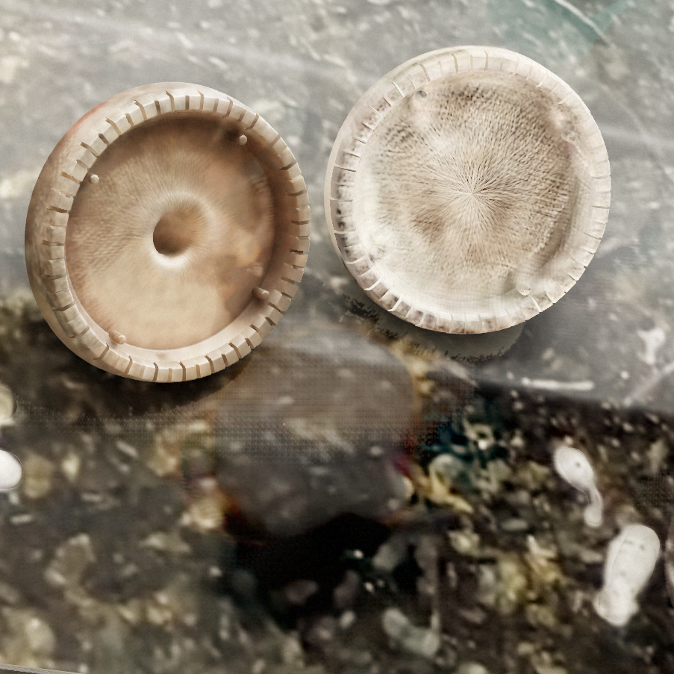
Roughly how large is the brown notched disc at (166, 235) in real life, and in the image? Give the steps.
Real size ≈ 8.1 cm
Endpoints: (100, 368), (234, 99)
Apparent size = √((234 - 100)² + (368 - 99)²) = 301 px
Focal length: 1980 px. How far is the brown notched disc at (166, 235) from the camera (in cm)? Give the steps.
Depth = focal length × real size / apparent size = 1980 × 8.1 / 301 = 53.3 cm
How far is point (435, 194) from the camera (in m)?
0.574
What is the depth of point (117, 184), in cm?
52.8
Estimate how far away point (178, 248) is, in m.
0.547
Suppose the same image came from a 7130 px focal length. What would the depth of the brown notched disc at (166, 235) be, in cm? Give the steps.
Depth = focal length × real size / apparent size = 7130 × 8.1 / 301 = 191.9 cm
